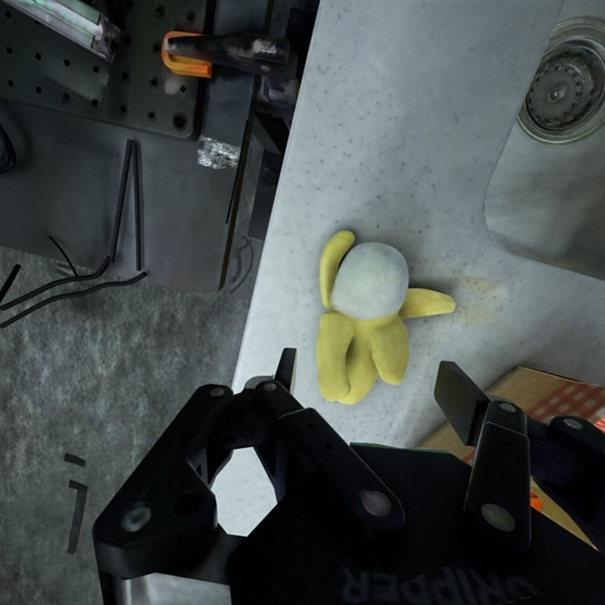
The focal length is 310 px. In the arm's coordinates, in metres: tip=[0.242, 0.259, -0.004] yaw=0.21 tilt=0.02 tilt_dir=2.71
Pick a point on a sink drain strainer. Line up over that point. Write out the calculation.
Sink drain strainer: pixel (556, 89)
Spot straight below the gripper: (355, 333)
Gap right in the image: about 0.217 m
Gap up in the image: about 0.229 m
Image right, in the arm's axes = (cos(yaw), sin(yaw)) = (cos(0.21), sin(0.21)) = (0.978, 0.208)
Image up, in the arm's axes = (-sin(yaw), cos(yaw)) = (-0.208, 0.978)
Move = gap right * image right + gap up * image up = 0.217 * (0.978, 0.208) + 0.229 * (-0.208, 0.978) = (0.165, 0.269) m
Goal = tip + move = (0.242, 0.259) + (0.165, 0.269) = (0.407, 0.528) m
Length of the move = sqrt(0.165^2 + 0.269^2) = 0.316 m
Lined up already (within 0.02 m)? 0.316 >= 0.02, so no
